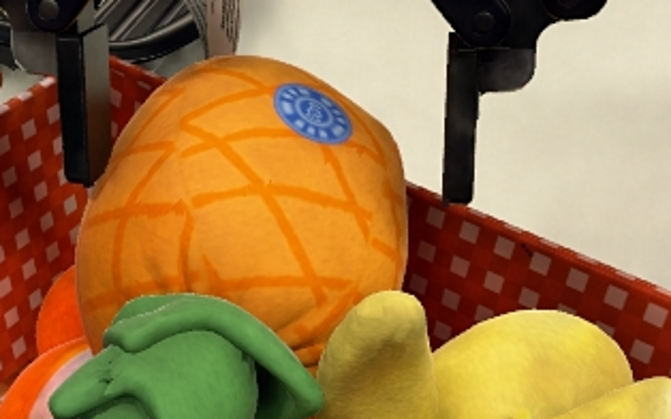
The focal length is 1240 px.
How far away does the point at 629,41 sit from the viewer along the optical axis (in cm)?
62.8

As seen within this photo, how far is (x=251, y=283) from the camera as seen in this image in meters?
0.283

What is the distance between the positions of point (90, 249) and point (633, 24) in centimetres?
41.8

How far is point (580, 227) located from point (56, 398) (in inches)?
12.12

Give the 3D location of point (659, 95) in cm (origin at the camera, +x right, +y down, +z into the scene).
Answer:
(14.9, -5.3, 59.0)

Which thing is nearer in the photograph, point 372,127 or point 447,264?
point 372,127

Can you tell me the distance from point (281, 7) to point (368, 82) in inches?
3.17

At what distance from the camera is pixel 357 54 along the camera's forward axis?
60.3cm

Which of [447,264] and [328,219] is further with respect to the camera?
[447,264]

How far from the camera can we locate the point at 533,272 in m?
0.338

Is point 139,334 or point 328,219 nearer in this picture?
point 139,334

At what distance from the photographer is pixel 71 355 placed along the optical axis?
0.324 m

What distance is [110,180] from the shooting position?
30.6 cm

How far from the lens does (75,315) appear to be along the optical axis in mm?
372

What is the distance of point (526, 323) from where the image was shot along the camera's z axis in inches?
12.01

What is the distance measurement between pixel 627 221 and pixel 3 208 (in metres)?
0.257

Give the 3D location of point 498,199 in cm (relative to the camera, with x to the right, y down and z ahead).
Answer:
(6.7, -0.4, 51.8)
